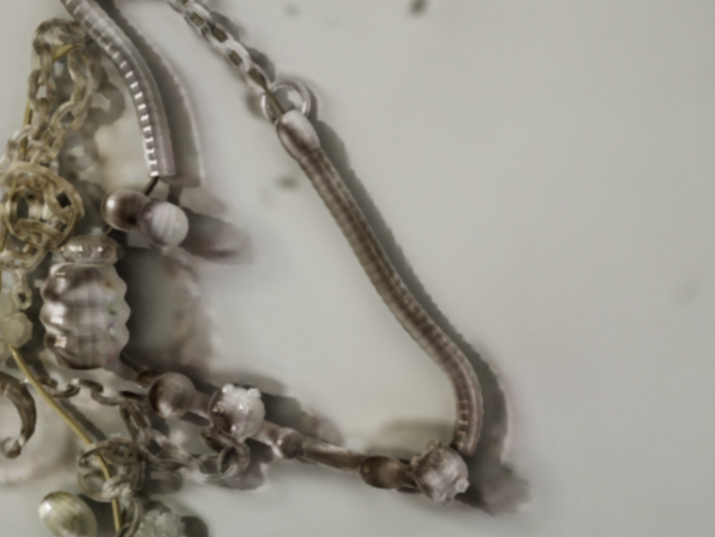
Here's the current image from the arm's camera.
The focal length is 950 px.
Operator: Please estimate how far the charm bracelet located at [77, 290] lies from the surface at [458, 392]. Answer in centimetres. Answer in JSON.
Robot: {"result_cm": 4.8}
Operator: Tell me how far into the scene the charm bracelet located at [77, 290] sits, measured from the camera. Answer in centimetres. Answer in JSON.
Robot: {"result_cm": 11.3}
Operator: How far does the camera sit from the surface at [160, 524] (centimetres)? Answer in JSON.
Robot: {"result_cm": 12.1}
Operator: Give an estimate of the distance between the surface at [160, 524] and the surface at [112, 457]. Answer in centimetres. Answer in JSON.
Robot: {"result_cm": 1.1}
